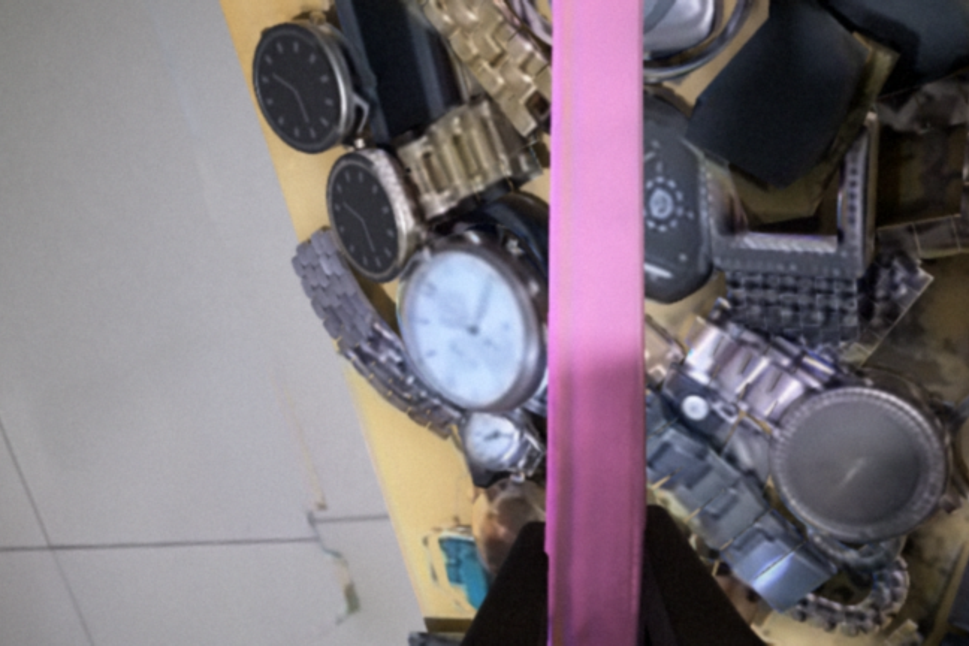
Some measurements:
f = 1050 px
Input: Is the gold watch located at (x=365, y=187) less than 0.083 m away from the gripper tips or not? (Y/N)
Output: N
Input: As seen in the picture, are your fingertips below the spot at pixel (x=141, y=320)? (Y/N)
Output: Y
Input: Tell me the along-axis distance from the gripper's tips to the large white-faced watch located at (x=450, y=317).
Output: 0.130 m
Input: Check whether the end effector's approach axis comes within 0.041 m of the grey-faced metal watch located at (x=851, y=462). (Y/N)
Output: N
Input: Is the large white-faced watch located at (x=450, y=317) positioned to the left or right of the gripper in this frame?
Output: left
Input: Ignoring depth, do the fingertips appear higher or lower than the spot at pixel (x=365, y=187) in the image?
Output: lower
